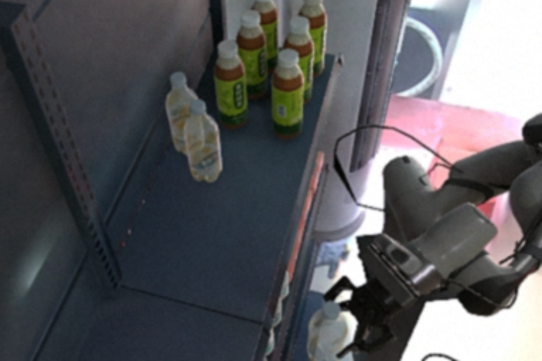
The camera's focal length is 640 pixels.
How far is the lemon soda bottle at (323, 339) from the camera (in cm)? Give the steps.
Actual size ~ 6.5 cm
Edges: (308, 338), (346, 341)
Size in the image = sqrt((346 - 308)**2 + (341 - 338)**2) = 38 px
Depth = focal length * actual size / size in the image = 640 * 6.5 / 38 = 109.5 cm
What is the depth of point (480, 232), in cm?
109.0
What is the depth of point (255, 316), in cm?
113.0
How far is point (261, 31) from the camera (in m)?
1.320
